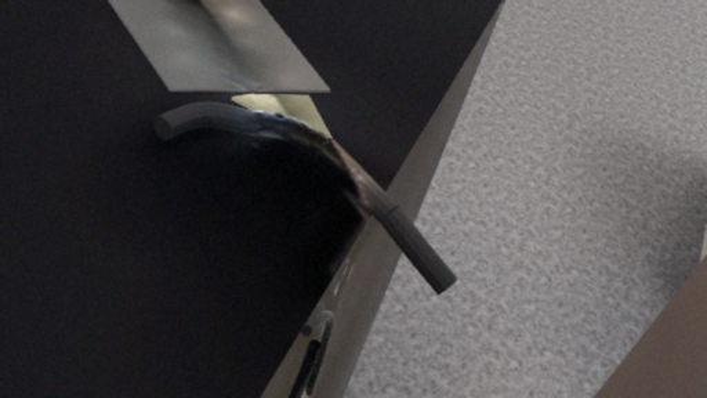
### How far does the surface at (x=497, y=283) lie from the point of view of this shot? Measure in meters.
1.20

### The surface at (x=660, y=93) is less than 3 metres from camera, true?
yes

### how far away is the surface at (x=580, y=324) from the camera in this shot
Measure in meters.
1.18

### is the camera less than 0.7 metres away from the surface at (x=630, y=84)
no

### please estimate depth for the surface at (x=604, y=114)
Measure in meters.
1.53

